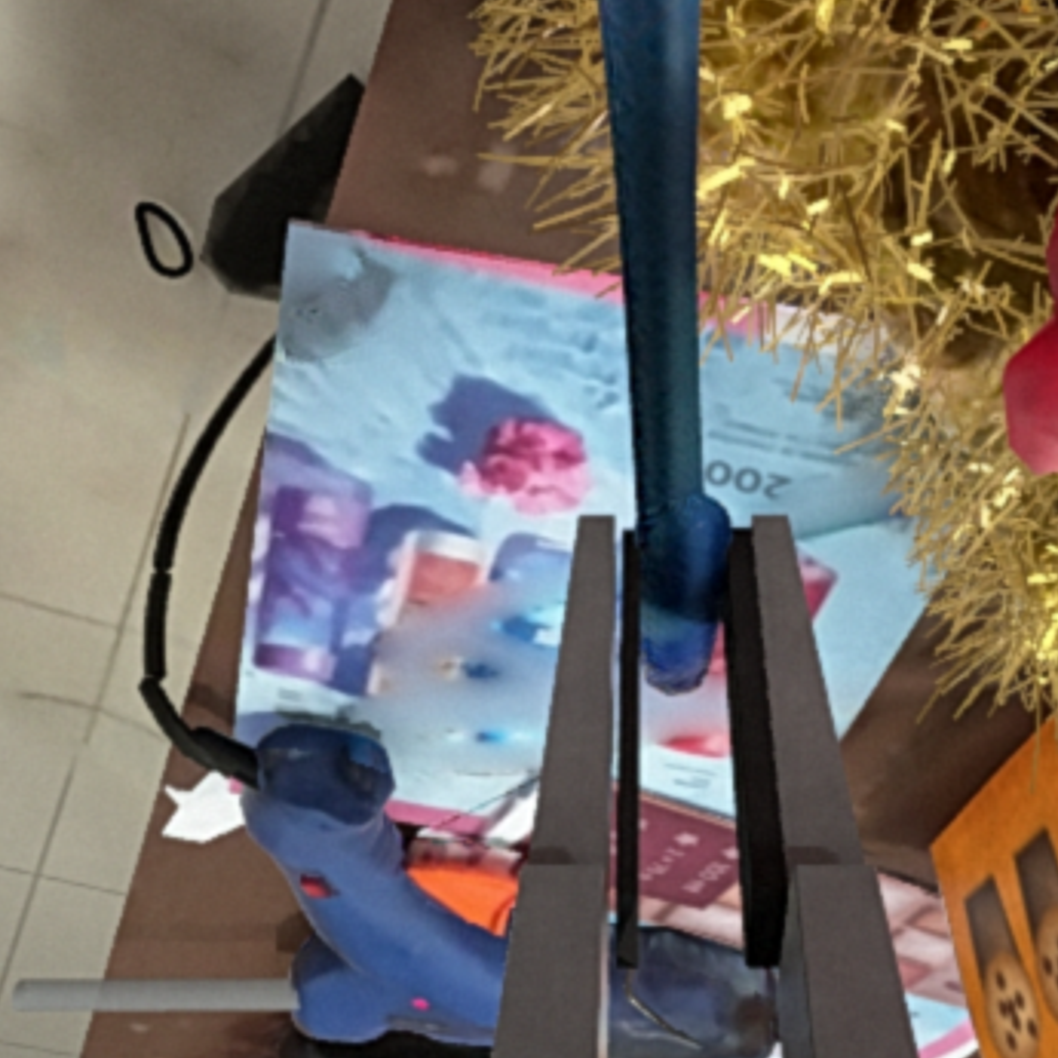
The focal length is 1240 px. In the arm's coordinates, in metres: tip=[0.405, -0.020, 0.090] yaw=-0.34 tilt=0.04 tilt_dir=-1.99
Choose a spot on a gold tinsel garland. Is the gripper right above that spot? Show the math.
Gold tinsel garland: pixel (900, 32)
Where the gripper would land: (672, 180)
Offset right in the picture ≈ 0.035 m
Offset up in the picture ≈ 0.025 m
Picture right, in the arm's axes = (cos(yaw), sin(yaw)) = (cos(-0.34), sin(-0.34)) = (0.943, -0.333)
Picture up, in the arm's axes = (-sin(yaw), cos(yaw)) = (0.333, 0.943)
Move = offset right × picture right + offset up × picture up = 0.035 × (0.943, -0.333) + 0.025 × (0.333, 0.943) = (0.041, 0.012) m
New position = tip + move = (0.405, -0.020) + (0.041, 0.012) = (0.446, -0.008) m
Distance to move = √(0.041² + 0.012²) = 0.043 m
Lined up (within 0.02 m)? 0.043 ≥ 0.02, so no
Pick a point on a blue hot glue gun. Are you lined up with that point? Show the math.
Blue hot glue gun: pixel (415, 970)
Where the gripper would land: (672, 180)
Offset right in the picture ≈ -0.080 m
Offset up in the picture ≈ -0.296 m
Picture right, in the arm's axes = (cos(yaw), sin(yaw)) = (cos(-0.34), sin(-0.34)) = (0.943, -0.333)
Picture up, in the arm's axes = (-sin(yaw), cos(yaw)) = (0.333, 0.943)
Move = offset right × picture right + offset up × picture up = -0.080 × (0.943, -0.333) + (-0.296) × (0.333, 0.943) = (-0.174, -0.252) m
New position = tip + move = (0.405, -0.020) + (-0.174, -0.252) = (0.231, -0.272) m
Distance to move = √((-0.174)² + (-0.252)²) = 0.306 m
Lined up (within 0.02 m)? 0.306 ≥ 0.02, so no
